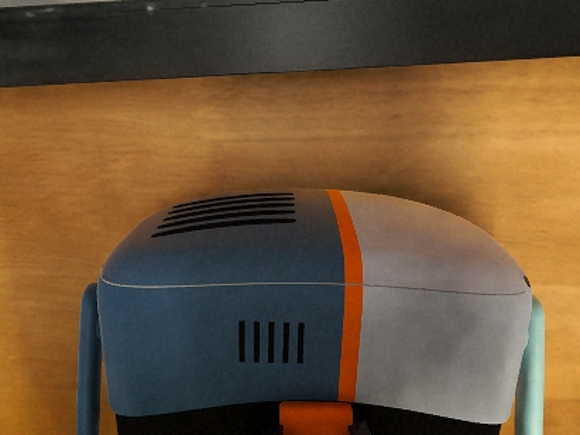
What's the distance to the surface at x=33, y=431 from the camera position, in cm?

Its depth is about 29.9 centimetres.

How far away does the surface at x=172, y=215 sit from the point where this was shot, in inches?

That's 8.0 inches.

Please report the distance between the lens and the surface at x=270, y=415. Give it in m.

0.169 metres from the camera.

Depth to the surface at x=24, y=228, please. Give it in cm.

I'd estimate 25.2 centimetres.

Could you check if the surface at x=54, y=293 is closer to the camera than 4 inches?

No.

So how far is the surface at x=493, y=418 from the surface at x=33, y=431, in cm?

Estimated: 27.2 centimetres.

